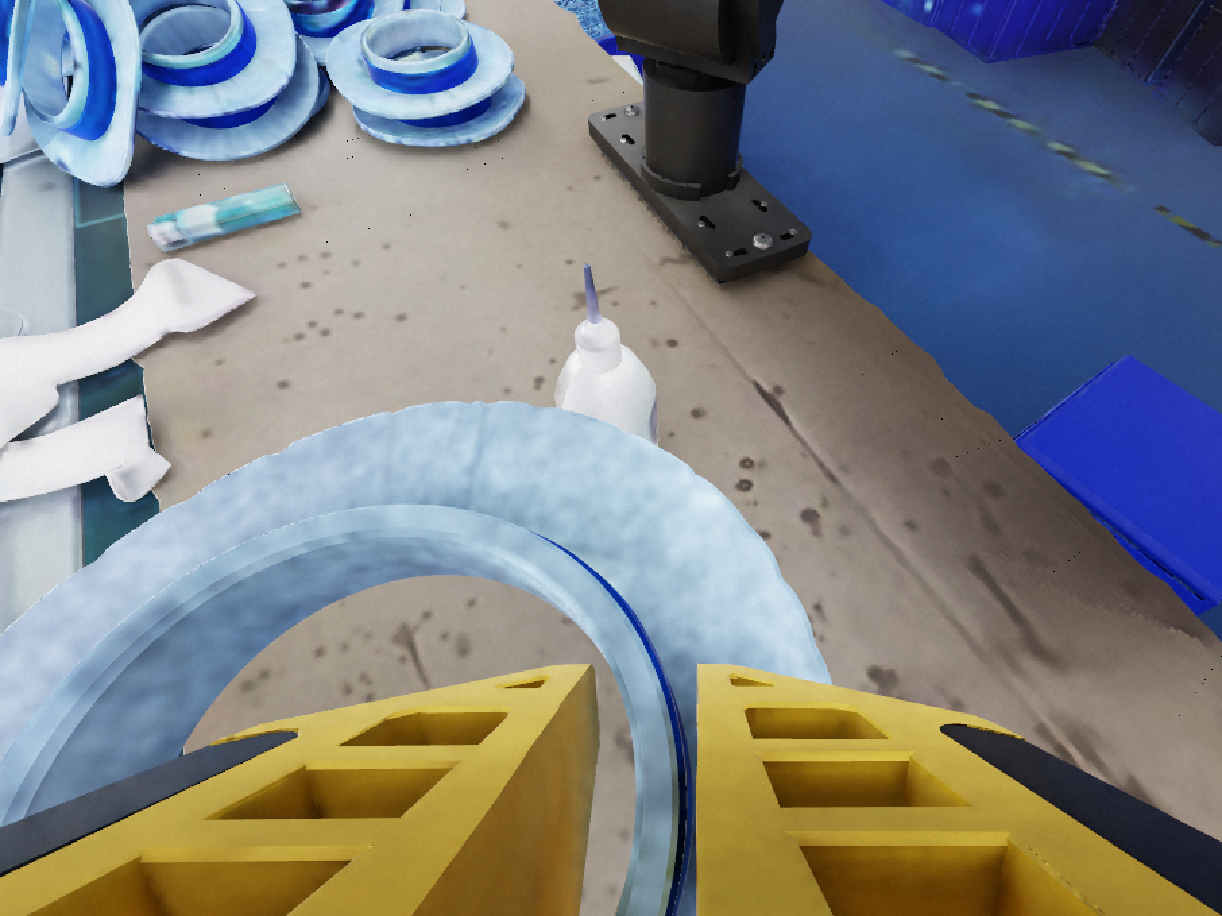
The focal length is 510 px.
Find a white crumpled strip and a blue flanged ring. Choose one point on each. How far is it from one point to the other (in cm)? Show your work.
White crumpled strip: pixel (96, 452), depth: about 24.2 cm
Blue flanged ring: pixel (413, 89), depth: about 37.0 cm
Offset in the image plane: about 28.9 cm
Depth offset = 37.0 - 24.2 = 12.8 cm
Straight-line distance = sqrt(offset in the image plane^2 + depth offset^2) = sqrt(28.9^2 + 12.8^2) = 31.6 cm
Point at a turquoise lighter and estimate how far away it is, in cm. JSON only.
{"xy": [174, 235], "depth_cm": 31.8}
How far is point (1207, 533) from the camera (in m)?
0.618
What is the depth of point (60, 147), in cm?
35.7
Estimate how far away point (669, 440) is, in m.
0.267
